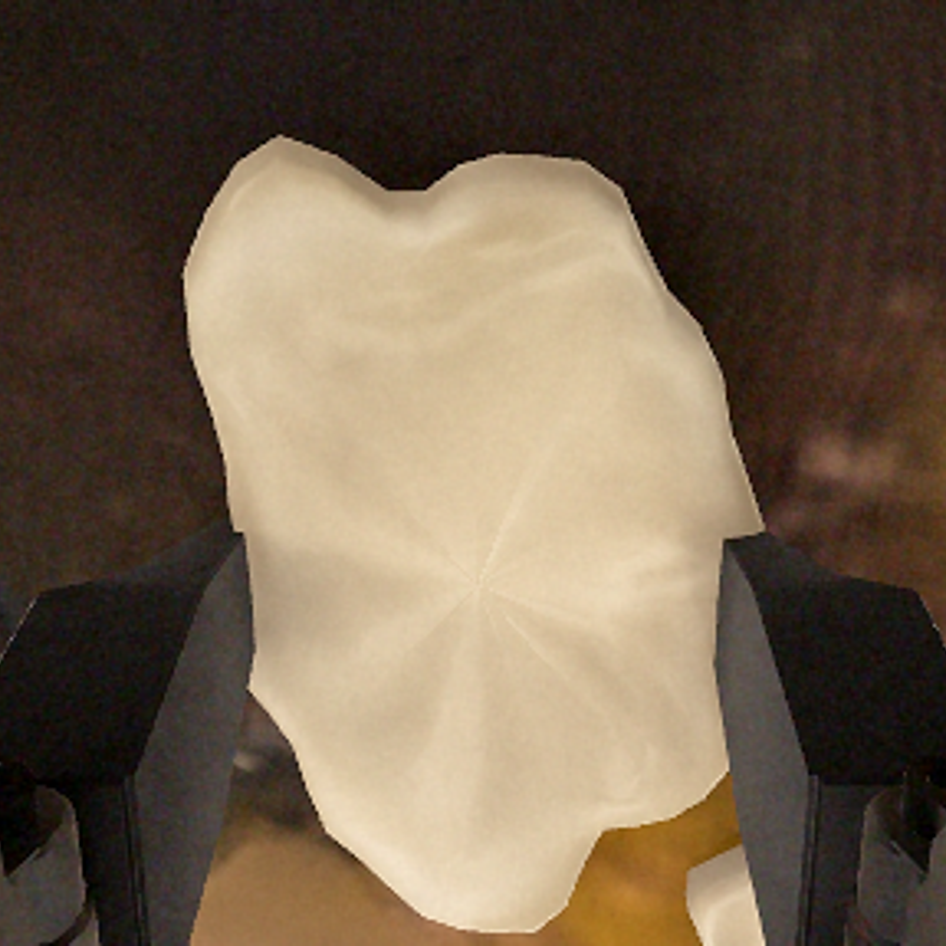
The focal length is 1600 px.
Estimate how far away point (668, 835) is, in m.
0.183
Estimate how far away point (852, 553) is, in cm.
16.7
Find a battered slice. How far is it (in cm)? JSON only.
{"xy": [376, 392], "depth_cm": 13.2}
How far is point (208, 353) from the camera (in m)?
0.128
